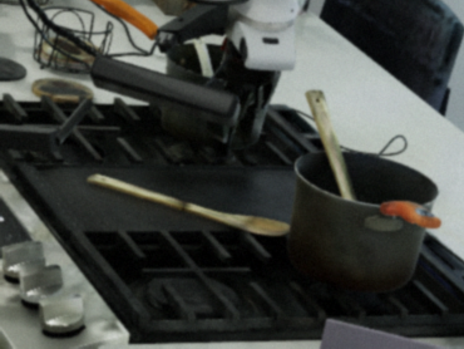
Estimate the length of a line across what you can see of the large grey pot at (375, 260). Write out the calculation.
Actual size ≈ 17.6 cm
Opposite edges: (291, 215), (426, 228)
Size in pixels = √((426 − 291)² + (228 − 215)²) = 136 px
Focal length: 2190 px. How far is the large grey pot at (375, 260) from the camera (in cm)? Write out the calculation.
Depth = focal length × actual size ÷ size in pixels = 2190 × 17.6 ÷ 136 = 283.4 cm
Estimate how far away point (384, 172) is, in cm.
293.9
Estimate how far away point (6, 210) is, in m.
2.904
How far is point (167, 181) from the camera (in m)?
3.072
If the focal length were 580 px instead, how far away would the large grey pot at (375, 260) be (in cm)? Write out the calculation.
Depth = focal length × actual size ÷ size in pixels = 580 × 17.6 ÷ 136 = 75.1 cm
